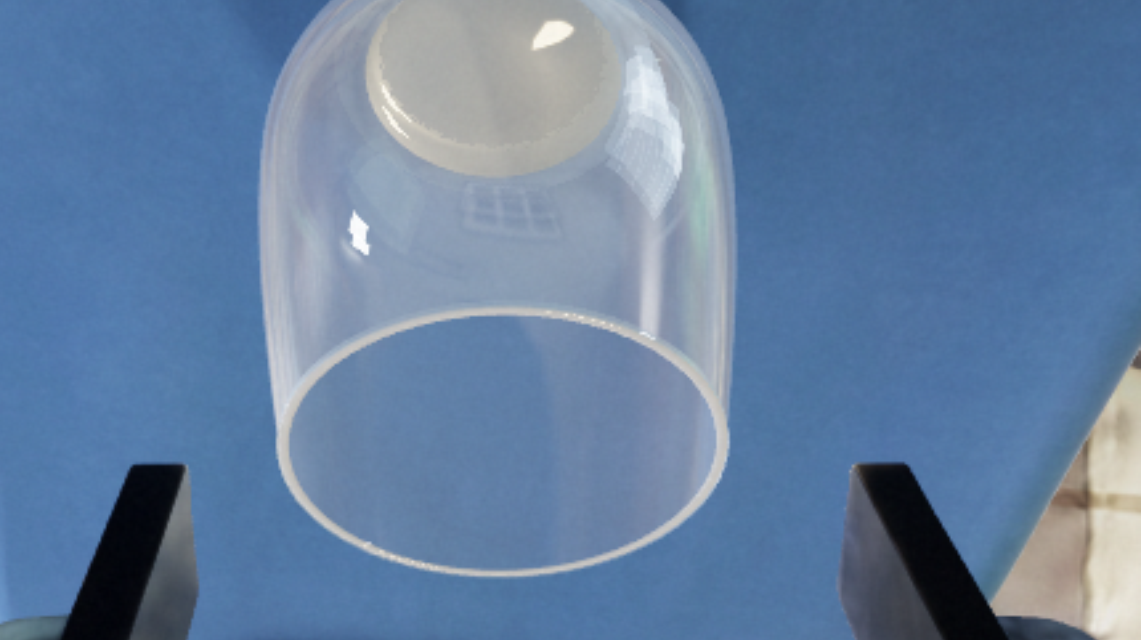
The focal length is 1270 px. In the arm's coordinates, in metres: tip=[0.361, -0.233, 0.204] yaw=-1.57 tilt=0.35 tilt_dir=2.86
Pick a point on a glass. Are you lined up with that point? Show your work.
Glass: at (524, 280)
Going straight down, the gripper lands at: (550, 34)
Offset right in the image ≈ 0.000 m
Offset up in the image ≈ 0.021 m (as if seen from straight overhead; perspective puts the point's pixel below the landing spot)
Image right, in the arm's axes = (cos(yaw), sin(yaw)) = (cos(-1.57), sin(-1.57)) = (0.001, -1.000)
Image up, in the arm's axes = (-sin(yaw), cos(yaw)) = (1.000, 0.001)
Move = offset right × image right + offset up × image up = 0.000 × (0.001, -1.000) + 0.021 × (1.000, 0.001) = (0.021, 0.000) m
Goal = tip + move = (0.361, -0.233) + (0.021, 0.000) = (0.382, -0.233) m
Length of the move = √(0.021² + 0.000²) = 0.021 m
Lined up (within 0.02 m)? 0.021 ≥ 0.02, so no
